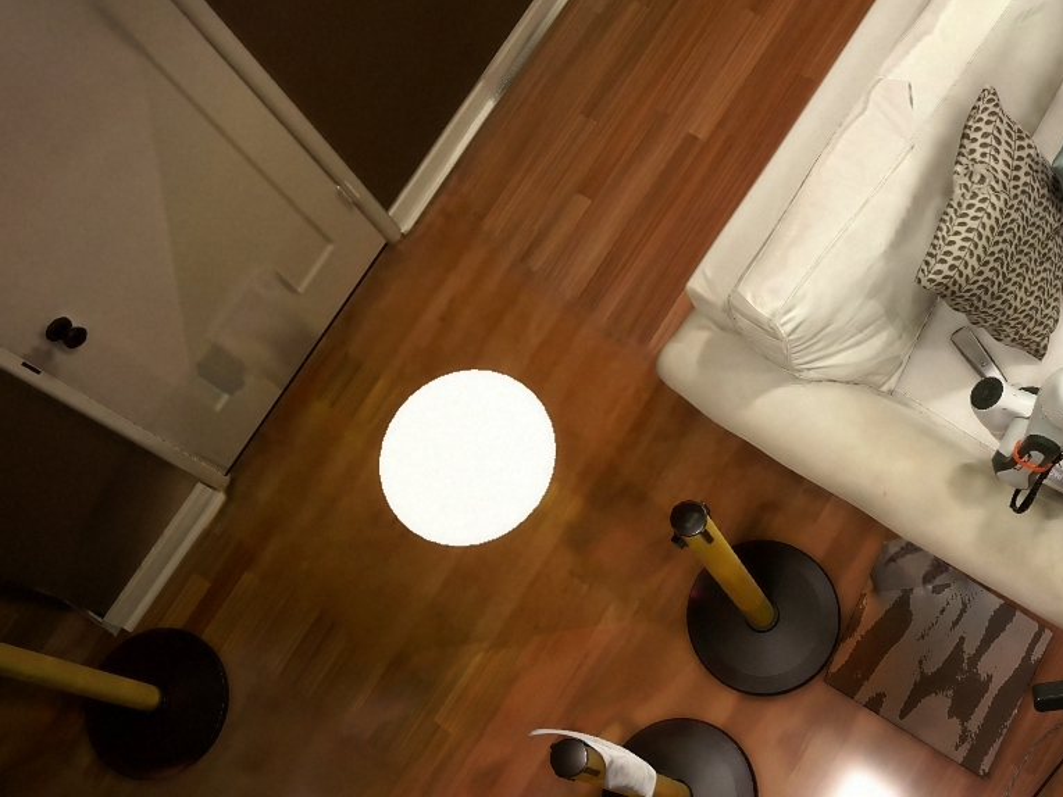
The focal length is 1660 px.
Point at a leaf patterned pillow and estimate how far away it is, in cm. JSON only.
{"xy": [1013, 206], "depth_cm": 323.2}
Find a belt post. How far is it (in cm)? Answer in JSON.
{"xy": [698, 754], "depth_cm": 376.3}
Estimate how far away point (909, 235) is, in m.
3.380
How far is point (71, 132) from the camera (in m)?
3.124
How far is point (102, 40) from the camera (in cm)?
307.8
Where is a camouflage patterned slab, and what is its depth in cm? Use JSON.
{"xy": [917, 625], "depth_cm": 378.0}
